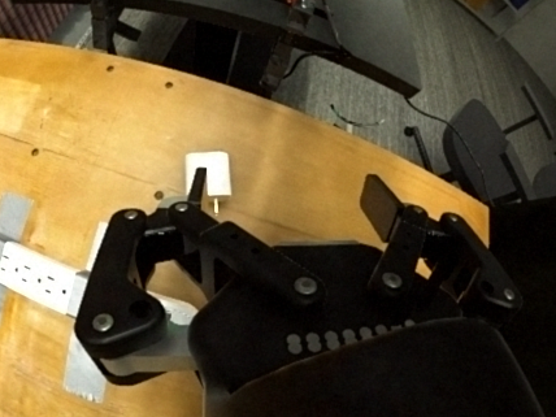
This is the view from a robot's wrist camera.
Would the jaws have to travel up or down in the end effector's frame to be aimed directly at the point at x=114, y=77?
Up.
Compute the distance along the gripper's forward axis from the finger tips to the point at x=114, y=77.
Around 18.9 centimetres.
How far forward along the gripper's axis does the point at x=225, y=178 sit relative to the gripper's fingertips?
Around 9.2 centimetres.
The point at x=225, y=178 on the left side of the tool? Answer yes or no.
Yes.
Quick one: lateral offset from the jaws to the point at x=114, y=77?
17.2 centimetres left.
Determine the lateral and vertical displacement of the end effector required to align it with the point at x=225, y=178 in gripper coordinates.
3.8 centimetres left, 4.7 centimetres down.
